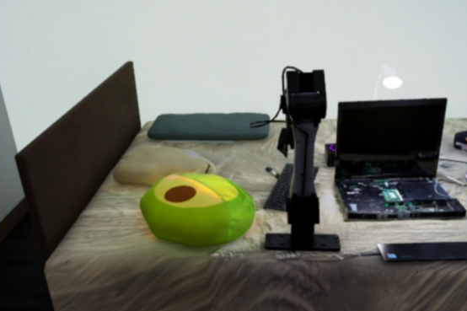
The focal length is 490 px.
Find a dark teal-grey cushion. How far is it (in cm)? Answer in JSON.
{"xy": [163, 124], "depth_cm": 210.3}
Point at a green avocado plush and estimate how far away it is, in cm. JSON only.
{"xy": [204, 207], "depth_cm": 134.2}
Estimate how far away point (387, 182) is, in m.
1.59
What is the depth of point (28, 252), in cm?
223.4
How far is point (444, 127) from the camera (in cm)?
202.2
